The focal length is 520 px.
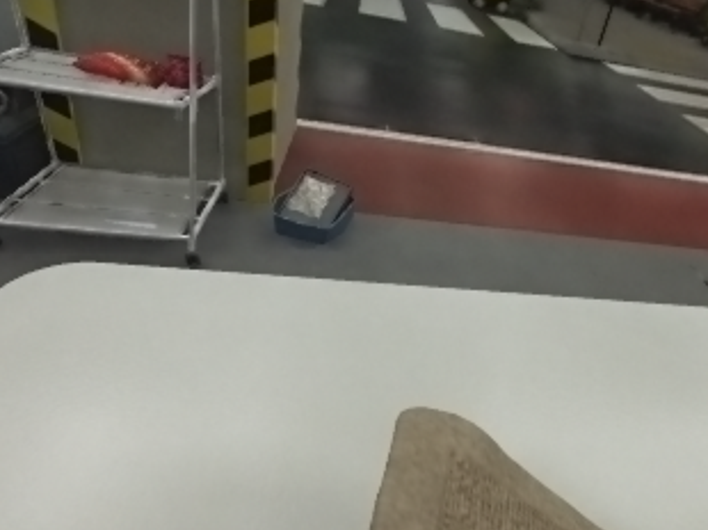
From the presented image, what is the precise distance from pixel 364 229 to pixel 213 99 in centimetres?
67.0

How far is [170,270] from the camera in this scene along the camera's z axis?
358 millimetres

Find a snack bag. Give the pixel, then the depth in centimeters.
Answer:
(117,62), 155.7 centimeters

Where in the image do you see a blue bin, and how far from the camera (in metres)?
[323,220], 1.868 metres

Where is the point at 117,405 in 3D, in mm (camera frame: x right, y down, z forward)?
(-103, 63, 274)

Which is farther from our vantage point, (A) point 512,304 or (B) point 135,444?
(A) point 512,304

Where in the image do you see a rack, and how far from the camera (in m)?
(129, 190), 1.855 m

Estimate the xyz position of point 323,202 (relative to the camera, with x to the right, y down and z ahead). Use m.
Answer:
(-0.079, -0.229, 1.880)

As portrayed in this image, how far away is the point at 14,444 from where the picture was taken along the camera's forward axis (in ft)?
0.842

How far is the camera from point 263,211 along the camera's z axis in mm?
1995

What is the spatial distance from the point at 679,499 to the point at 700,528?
0.048 ft

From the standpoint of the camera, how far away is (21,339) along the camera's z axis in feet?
1.000

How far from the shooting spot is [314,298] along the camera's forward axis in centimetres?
34.7

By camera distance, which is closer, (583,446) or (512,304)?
(583,446)

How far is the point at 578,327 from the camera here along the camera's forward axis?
34.1 centimetres

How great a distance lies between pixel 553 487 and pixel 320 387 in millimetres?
126

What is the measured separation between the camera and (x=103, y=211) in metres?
1.741

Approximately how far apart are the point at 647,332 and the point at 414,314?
166 mm

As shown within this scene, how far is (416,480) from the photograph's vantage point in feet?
0.442
